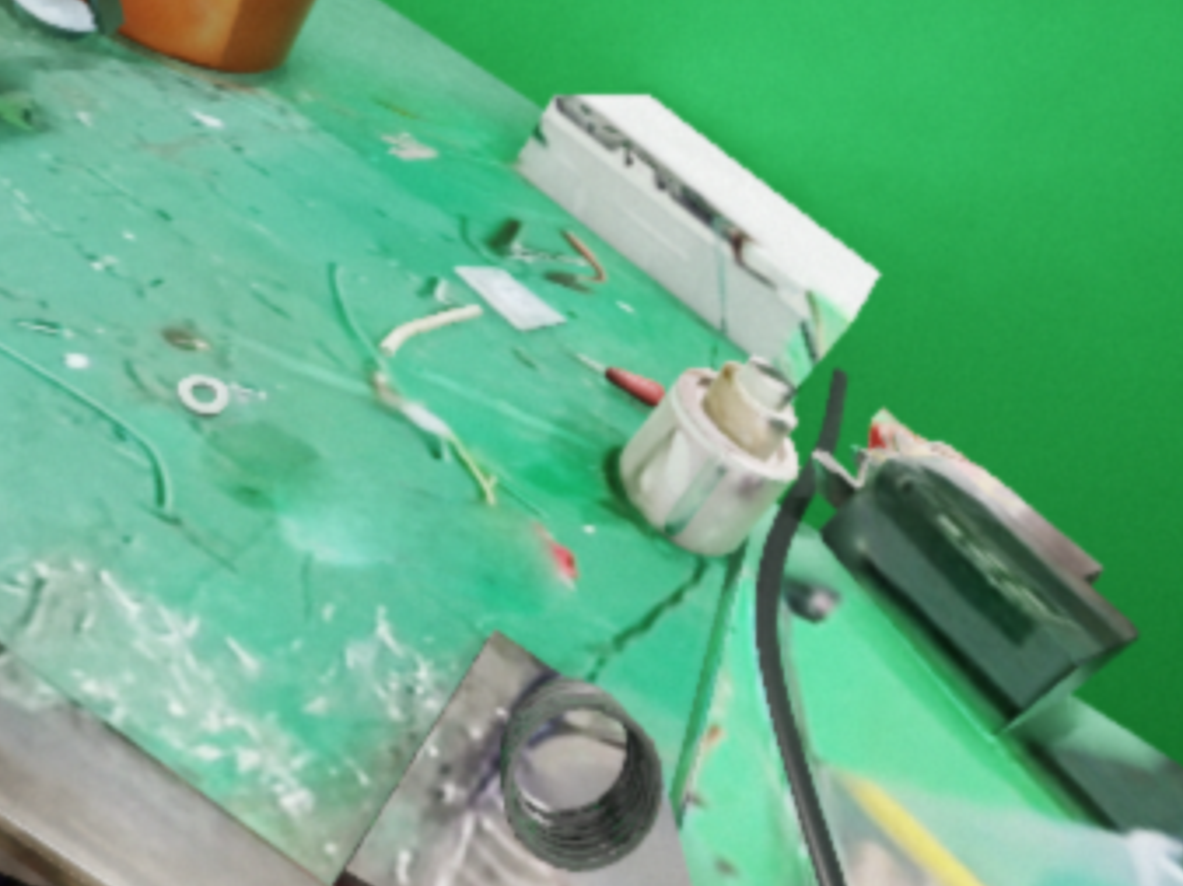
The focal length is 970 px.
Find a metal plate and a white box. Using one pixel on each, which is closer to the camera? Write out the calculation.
Metal plate: at (586, 814), depth ≈ 26.3 cm
White box: at (673, 232), depth ≈ 63.8 cm
Depths: 26.3 < 63.8
Answer: metal plate
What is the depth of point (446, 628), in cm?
32.5
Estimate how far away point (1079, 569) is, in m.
0.556
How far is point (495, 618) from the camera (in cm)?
34.1
